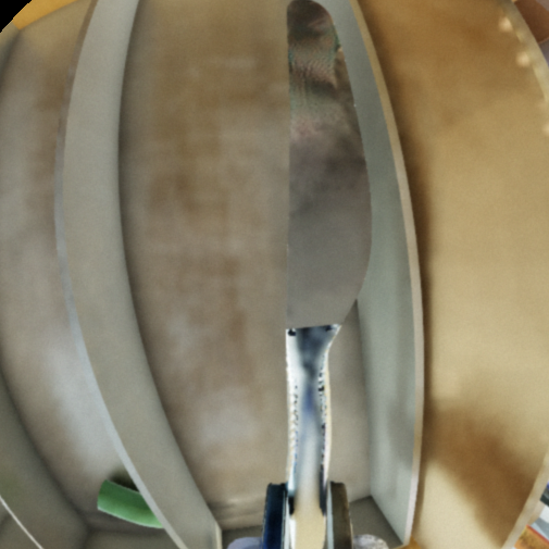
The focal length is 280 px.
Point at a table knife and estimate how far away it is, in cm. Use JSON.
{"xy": [315, 124], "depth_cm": 6.5}
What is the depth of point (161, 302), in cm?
11.8
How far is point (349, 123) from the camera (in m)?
0.065
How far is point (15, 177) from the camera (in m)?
0.085
